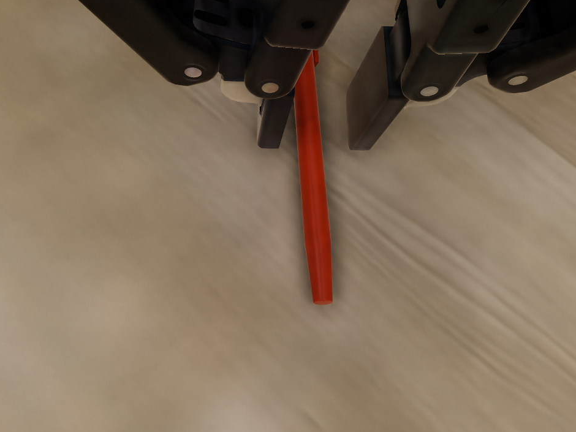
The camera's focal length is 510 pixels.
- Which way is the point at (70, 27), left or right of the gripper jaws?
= left
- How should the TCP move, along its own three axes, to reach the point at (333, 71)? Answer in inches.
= right: 0.5, then up: 1.1, then forward: 0.5
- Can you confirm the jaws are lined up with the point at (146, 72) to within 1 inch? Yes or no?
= No
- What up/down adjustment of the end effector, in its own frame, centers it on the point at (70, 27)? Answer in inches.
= up: 1.9
